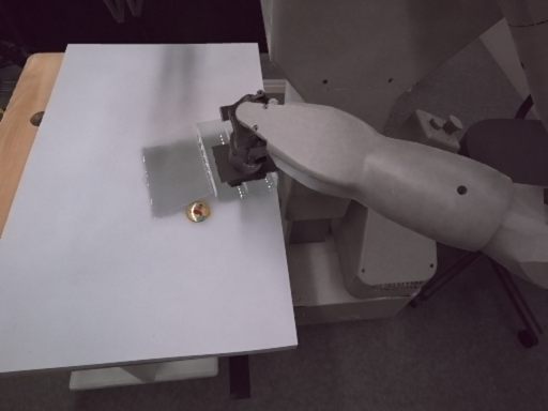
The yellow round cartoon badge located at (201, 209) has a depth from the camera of 0.683 m.
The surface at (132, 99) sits 0.847 m from the camera.
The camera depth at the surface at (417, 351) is 1.173 m.
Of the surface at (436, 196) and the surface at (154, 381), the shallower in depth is the surface at (436, 196).
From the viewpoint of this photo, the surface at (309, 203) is 0.860 m away.
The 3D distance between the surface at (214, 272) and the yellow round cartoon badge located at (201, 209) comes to 0.128 m.
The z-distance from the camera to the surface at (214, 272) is 0.623 m.
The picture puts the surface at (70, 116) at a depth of 0.805 m.
